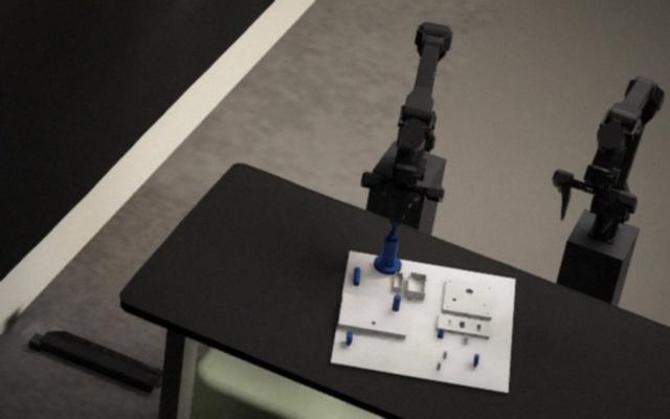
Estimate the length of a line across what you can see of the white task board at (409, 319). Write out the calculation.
Physical size: about 38.3 cm
Edges: (340, 307), (511, 337)
Apparent size = sqrt((511 - 340)^2 + (337 - 307)^2) = 174 px
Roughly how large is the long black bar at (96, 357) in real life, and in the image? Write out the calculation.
Physical size: about 37.5 cm
Edges: (34, 334), (160, 381)
Apparent size = sqrt((160 - 34)^2 + (381 - 334)^2) = 134 px
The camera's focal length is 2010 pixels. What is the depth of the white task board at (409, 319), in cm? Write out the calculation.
Distance from the camera = focal length * physical size / apparent size = 2010 * 38.3 / 174 = 442.4 cm
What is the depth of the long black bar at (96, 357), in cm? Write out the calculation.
Distance from the camera = focal length * physical size / apparent size = 2010 * 37.5 / 134 = 562.5 cm
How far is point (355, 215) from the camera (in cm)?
471.7
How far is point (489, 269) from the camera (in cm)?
462.2
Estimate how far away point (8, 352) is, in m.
5.465
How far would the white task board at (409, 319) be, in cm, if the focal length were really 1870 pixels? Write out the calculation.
Distance from the camera = focal length * physical size / apparent size = 1870 * 38.3 / 174 = 411.6 cm
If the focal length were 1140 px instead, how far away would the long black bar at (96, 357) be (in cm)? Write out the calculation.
Distance from the camera = focal length * physical size / apparent size = 1140 * 37.5 / 134 = 319.0 cm
